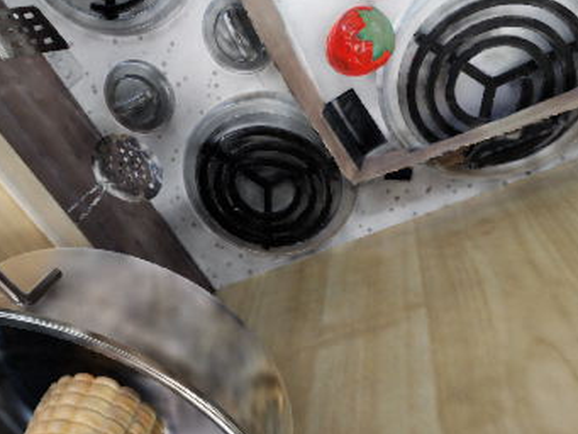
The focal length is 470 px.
1. Give the depth of the point at (183, 270) relative to the camera.
A) 0.719 m
B) 0.215 m
C) 0.393 m
D) 0.117 m
C) 0.393 m
2. Give the depth of the silver skimmer at (138, 192) relative to the camera.
A) 0.277 m
B) 0.082 m
C) 0.184 m
D) 0.123 m
A) 0.277 m
3. Give the depth of the point at (458, 99) relative to the camera.
A) 0.146 m
B) 0.301 m
C) 0.210 m
D) 0.102 m
B) 0.301 m
4. Give the depth of the point at (22, 178) relative to the camera.
A) 0.103 m
B) 0.058 m
C) 0.184 m
A) 0.103 m
5. Give the depth of the point at (265, 380) relative to the camera.
A) 0.097 m
B) 0.180 m
A) 0.097 m
6. Give the depth of the point at (511, 153) relative to the camera.
A) 0.464 m
B) 1.113 m
C) 0.299 m
D) 0.718 m
C) 0.299 m
7. Depth reading at the point at (150, 170)?
A) 0.122 m
B) 0.293 m
C) 0.189 m
D) 0.455 m
B) 0.293 m
8. 0.12 m — is the point at (492, 17) closer than that to the camera?
A) Yes
B) No
B) No
